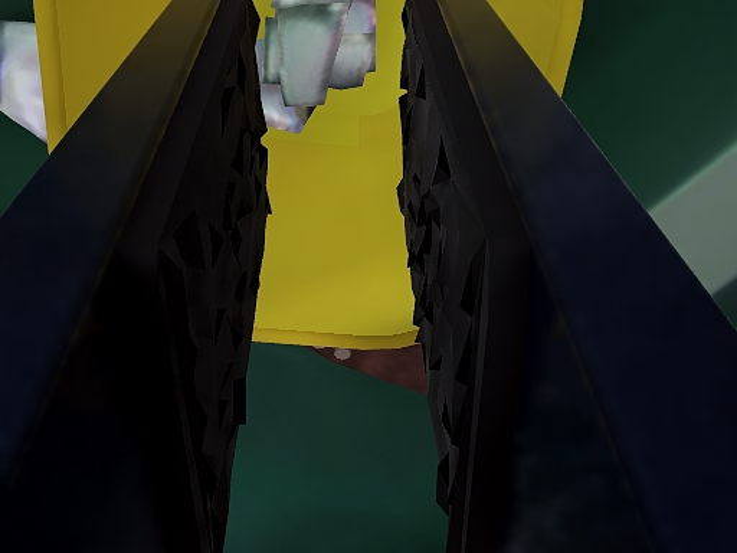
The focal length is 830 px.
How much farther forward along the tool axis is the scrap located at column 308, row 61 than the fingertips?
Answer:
4.0 cm
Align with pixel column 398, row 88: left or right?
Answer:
right
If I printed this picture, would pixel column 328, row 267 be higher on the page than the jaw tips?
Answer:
no
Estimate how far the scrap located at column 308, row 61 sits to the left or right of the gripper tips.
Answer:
left 0.4 cm
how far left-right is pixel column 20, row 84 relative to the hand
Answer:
left 5.2 cm
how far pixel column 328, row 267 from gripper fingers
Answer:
3.1 cm
